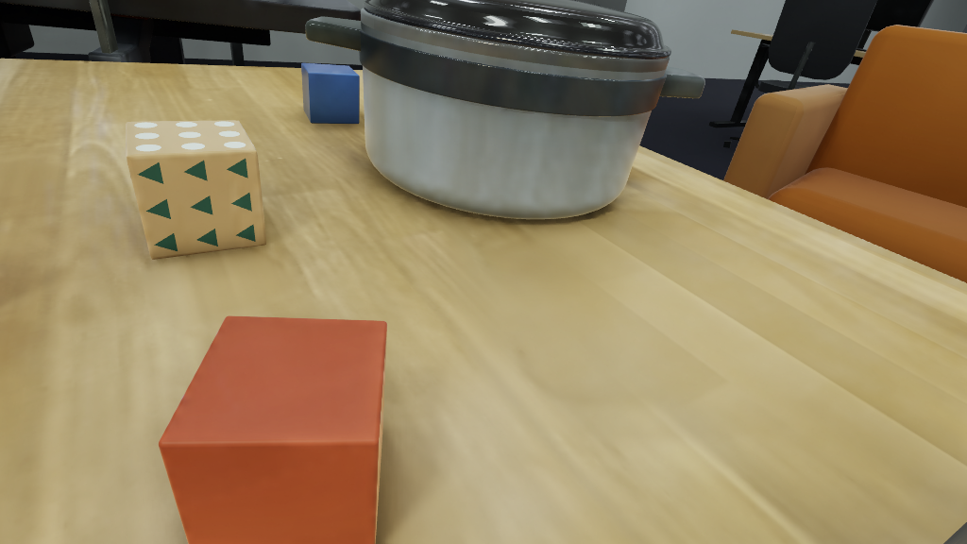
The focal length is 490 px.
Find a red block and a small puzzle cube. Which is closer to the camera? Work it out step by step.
Red block: at (252, 408), depth ≈ 6.3 cm
Small puzzle cube: at (179, 181), depth ≈ 12.6 cm
Comparison: 6.3 < 12.6
Closer to the camera: red block
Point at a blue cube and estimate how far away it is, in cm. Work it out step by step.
Pixel: (338, 95)
Edge pixels: (330, 65), (330, 123)
Size in pixels = 123 - 65 = 58 px
True size ≈ 3.2 cm
Depth = focal length × true size / size in pixels = 490 × 3.2 / 58 = 27.0 cm
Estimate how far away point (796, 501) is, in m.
0.093
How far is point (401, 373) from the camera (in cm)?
10.9
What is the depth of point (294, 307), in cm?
12.3
